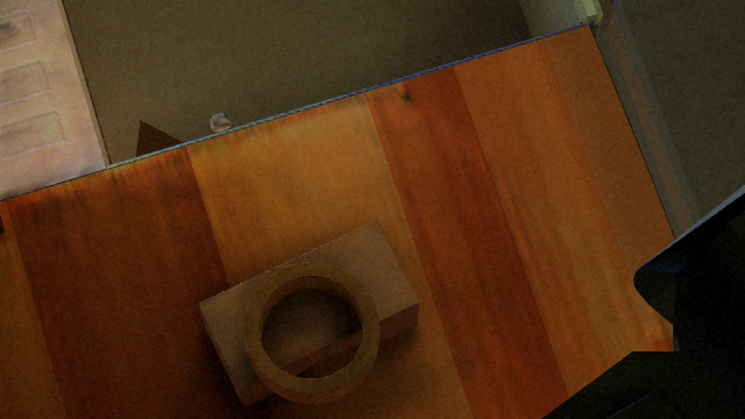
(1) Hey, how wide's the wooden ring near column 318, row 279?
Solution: About 0.039 m, judging by the image.
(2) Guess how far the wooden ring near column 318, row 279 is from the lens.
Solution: I'd estimate 0.676 m.
